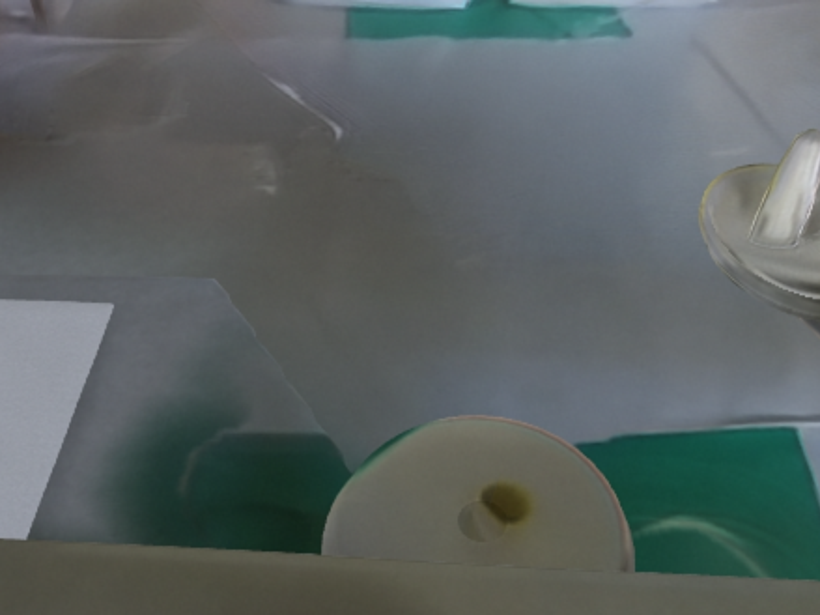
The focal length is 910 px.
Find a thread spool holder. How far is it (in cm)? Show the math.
Pixel: (779, 202)
Edges: (770, 248), (814, 129)
Span in the image = sqrt((814 - 770)^2 + (248 - 129)^2) = 127 px
Real span: about 6.4 cm
Distance = focal length * real span / span in the image = 910 * 6.4 / 127 = 45.9 cm
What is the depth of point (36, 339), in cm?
111.0
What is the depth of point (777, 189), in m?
0.465
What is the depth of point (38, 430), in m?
1.005
